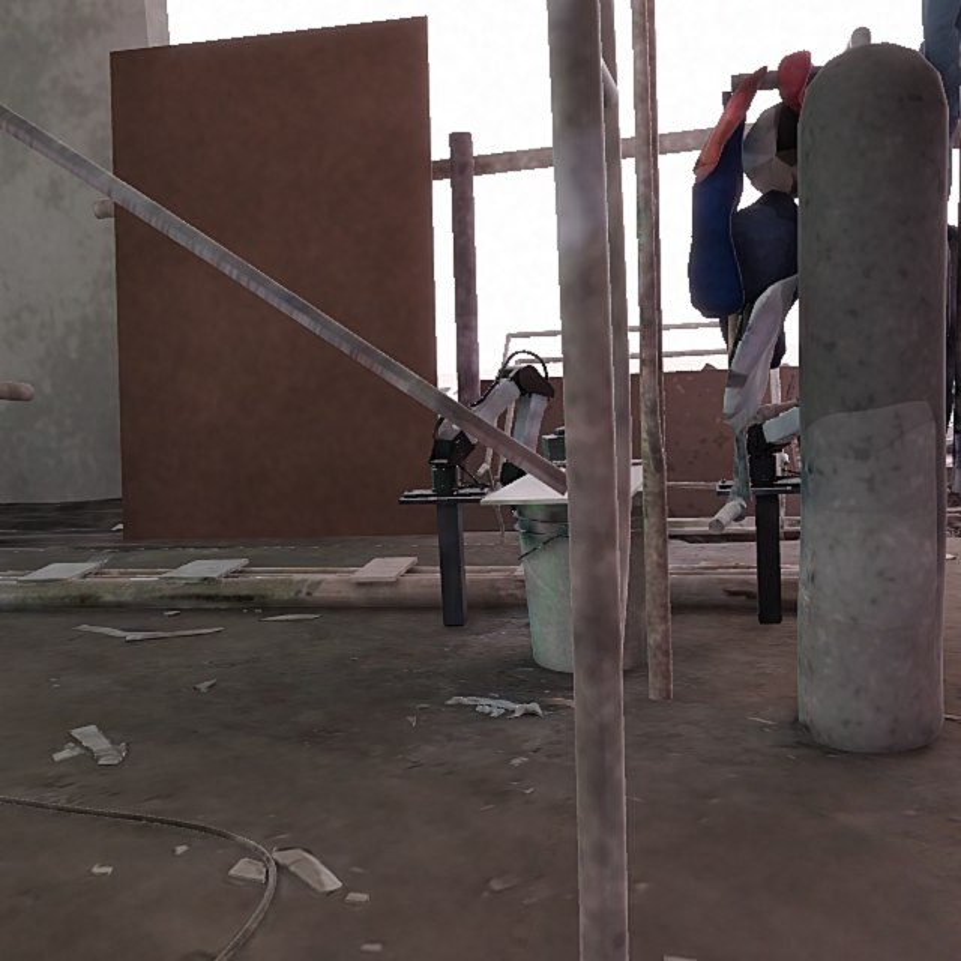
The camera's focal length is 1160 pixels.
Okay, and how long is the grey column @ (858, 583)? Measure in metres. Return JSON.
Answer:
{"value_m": 1.09}
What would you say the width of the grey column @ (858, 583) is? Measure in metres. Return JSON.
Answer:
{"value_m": 0.22}
